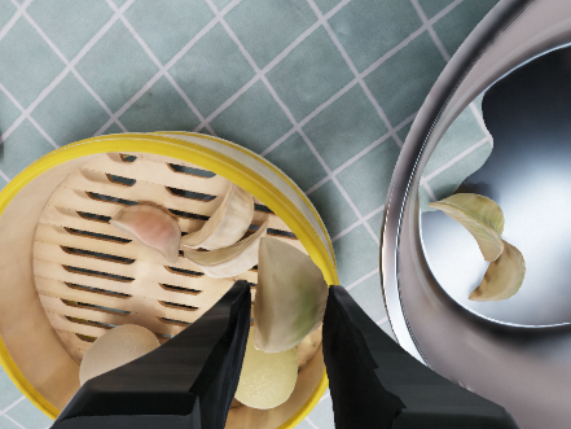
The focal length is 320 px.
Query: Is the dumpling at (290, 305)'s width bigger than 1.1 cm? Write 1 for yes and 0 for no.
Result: 1
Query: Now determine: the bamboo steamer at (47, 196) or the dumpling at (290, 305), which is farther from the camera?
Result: the bamboo steamer
